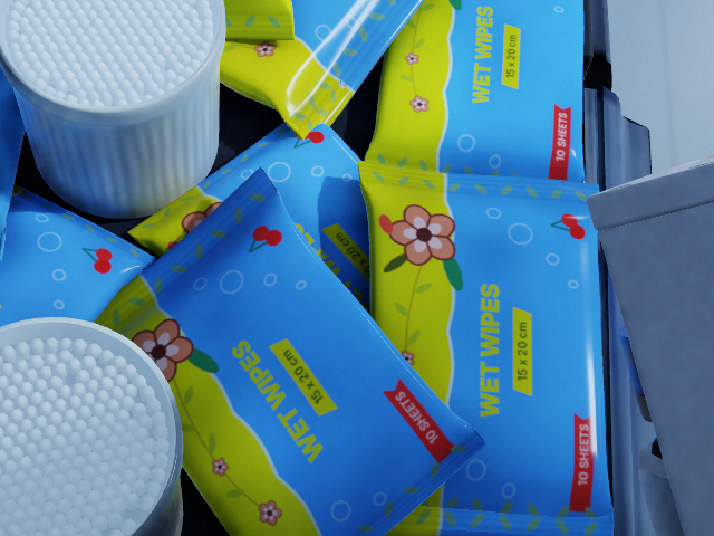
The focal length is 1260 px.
[INFO] viewer distance to the spot at (609, 409) (m): 0.464
[INFO] the white swab tub at pixel (105, 37) depth (from camera) (m): 0.417
[INFO] real distance the white swab tub at pixel (105, 37) to the spot at (626, 39) (m): 1.466
[INFO] the spot at (626, 39) depth (m): 1.786
[INFO] lens-to-spot at (317, 385) distance (m): 0.418
[INFO] the spot at (382, 128) camera depth (m): 0.489
[INFO] the spot at (348, 40) camera depth (m): 0.498
